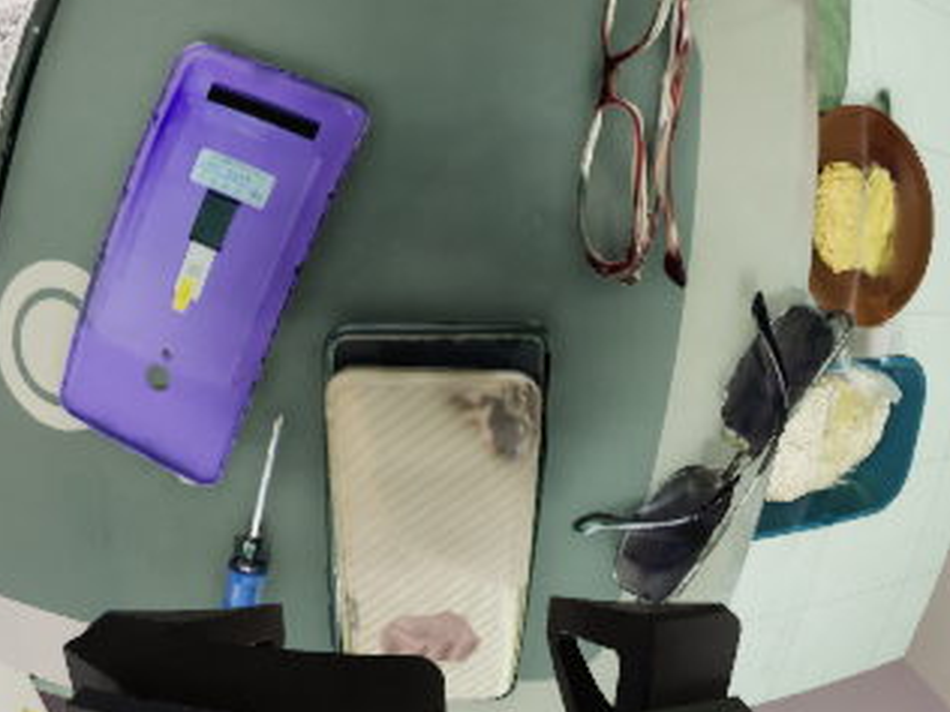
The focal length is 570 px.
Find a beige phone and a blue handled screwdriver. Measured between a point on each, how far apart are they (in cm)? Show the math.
Beige phone: at (440, 500), depth ≈ 18.4 cm
Blue handled screwdriver: at (248, 560), depth ≈ 20.1 cm
Difference in the image plane ≈ 7.9 cm
Depth difference = 20.1 − 18.4 = 1.7 cm
Straight-line distance = √(difference in the image plane² + depth difference²) = √(7.9² + 1.7²) = 8.1 cm
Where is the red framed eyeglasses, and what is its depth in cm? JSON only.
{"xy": [608, 241], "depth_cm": 17.1}
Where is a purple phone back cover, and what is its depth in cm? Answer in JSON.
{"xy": [202, 289], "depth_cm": 18.6}
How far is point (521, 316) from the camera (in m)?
0.191
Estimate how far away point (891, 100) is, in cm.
65.7
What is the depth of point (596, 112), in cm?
16.9
